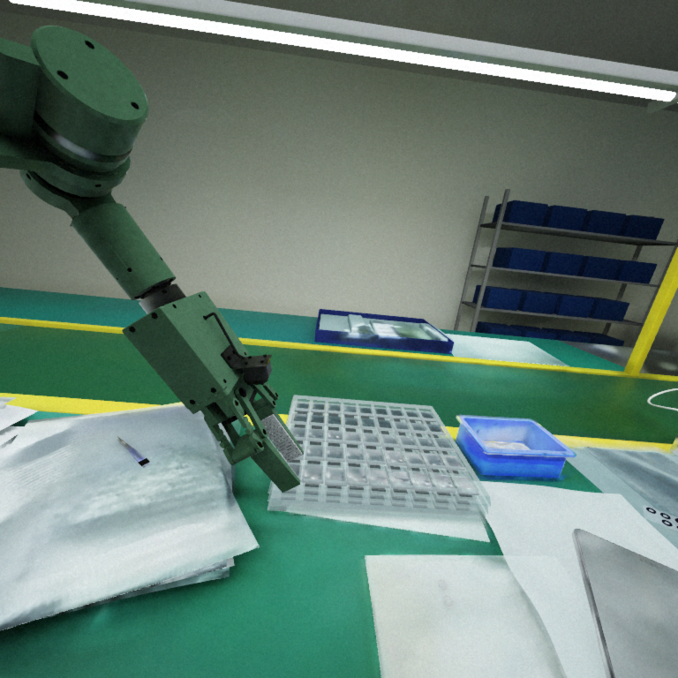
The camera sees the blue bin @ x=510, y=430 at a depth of fifty-three centimetres.
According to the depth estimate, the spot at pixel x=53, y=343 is seventy-six centimetres from the camera.
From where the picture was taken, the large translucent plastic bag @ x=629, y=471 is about forty-eight centimetres away.
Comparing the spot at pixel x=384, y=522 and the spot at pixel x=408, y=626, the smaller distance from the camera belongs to the spot at pixel x=408, y=626.
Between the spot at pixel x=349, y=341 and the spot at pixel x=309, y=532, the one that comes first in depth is the spot at pixel x=309, y=532.
